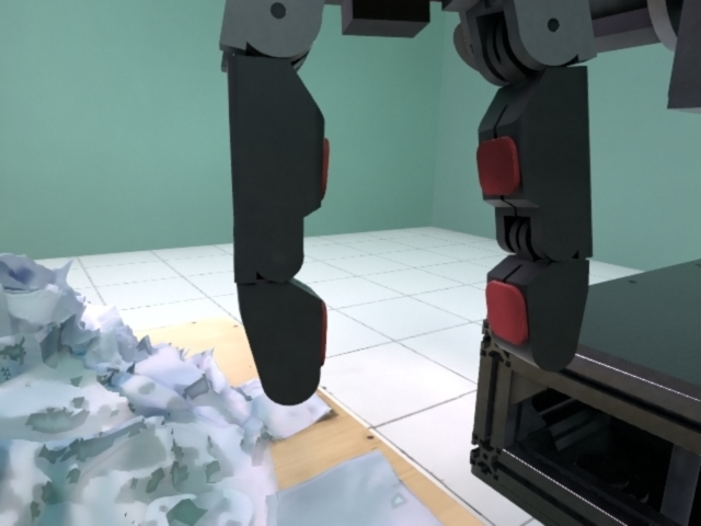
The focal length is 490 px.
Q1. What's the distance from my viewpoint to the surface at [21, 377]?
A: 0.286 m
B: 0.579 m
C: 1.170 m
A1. A

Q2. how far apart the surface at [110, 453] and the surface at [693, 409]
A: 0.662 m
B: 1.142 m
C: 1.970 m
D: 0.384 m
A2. D

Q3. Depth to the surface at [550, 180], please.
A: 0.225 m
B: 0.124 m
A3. A

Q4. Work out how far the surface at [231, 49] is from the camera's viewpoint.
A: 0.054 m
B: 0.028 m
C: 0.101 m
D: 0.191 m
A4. D

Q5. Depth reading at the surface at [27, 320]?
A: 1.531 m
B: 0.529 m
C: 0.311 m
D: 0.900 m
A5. C

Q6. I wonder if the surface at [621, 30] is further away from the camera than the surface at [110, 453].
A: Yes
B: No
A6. A

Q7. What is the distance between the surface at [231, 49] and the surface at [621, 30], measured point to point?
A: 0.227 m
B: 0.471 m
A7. B

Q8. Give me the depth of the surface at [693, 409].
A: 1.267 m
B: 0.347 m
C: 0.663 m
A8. B

